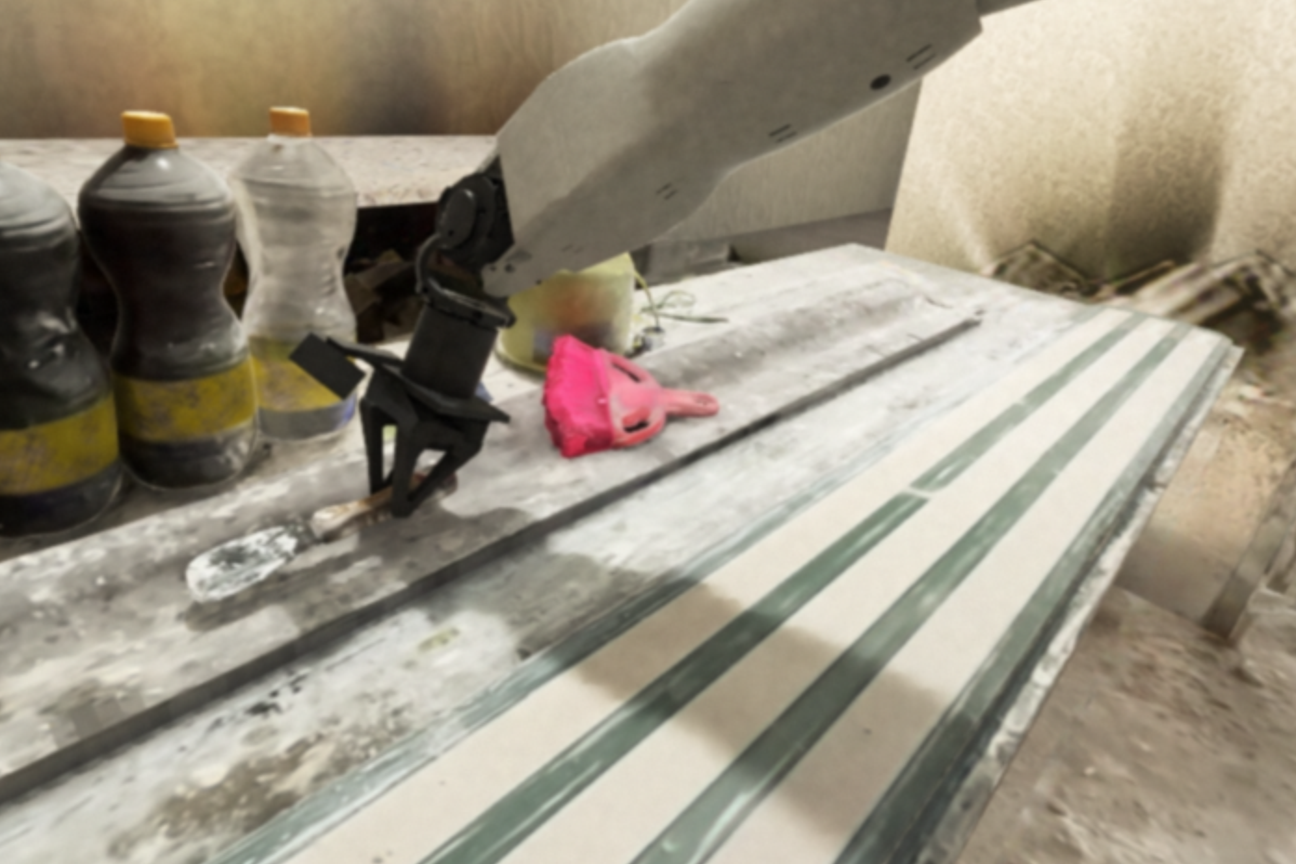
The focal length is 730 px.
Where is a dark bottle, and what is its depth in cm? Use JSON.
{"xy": [186, 257], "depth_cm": 53.0}
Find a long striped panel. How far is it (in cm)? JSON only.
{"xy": [675, 727], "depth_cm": 41.1}
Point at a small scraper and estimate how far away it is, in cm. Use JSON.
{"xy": [240, 556], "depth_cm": 48.1}
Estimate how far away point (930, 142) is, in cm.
185.1
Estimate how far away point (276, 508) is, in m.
0.545
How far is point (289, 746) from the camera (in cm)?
40.3
